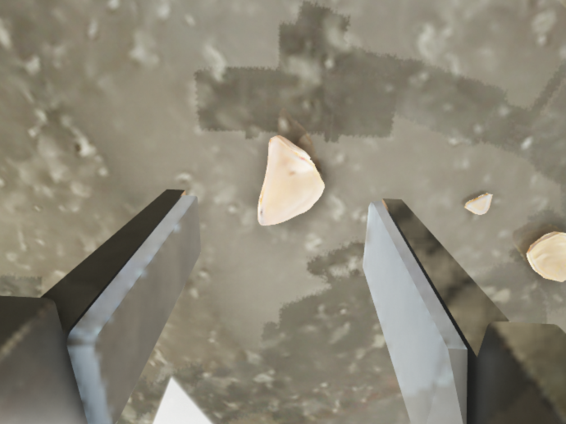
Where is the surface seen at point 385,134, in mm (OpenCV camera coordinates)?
(38, -28, 128)

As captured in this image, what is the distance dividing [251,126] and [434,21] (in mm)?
69

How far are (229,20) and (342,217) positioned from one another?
8.2 cm

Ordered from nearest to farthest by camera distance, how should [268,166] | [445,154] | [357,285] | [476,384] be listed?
[476,384], [268,166], [445,154], [357,285]

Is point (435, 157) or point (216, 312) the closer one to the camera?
point (435, 157)

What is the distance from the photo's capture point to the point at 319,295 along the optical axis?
0.521 feet

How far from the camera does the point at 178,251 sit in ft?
0.21

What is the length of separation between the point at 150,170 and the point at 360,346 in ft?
0.41

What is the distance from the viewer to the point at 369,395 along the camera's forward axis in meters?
0.18

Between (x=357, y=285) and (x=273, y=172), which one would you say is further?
(x=357, y=285)

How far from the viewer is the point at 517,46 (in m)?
0.12

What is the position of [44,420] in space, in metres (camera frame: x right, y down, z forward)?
(-0.023, 0.020, 0.035)

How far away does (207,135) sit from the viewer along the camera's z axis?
131 mm

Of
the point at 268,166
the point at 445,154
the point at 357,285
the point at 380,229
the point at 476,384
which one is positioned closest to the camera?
the point at 476,384

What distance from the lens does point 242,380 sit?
18.2cm

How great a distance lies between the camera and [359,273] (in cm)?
15.3

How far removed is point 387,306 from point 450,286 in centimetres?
1.4

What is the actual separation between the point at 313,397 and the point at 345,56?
16.3 centimetres

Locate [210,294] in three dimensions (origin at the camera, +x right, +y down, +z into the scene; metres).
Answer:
(-0.033, 0.038, 0.161)

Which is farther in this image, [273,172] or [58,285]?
[273,172]

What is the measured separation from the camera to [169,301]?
2.39 inches

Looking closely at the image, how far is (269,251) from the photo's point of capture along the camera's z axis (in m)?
0.15

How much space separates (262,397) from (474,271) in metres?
0.12
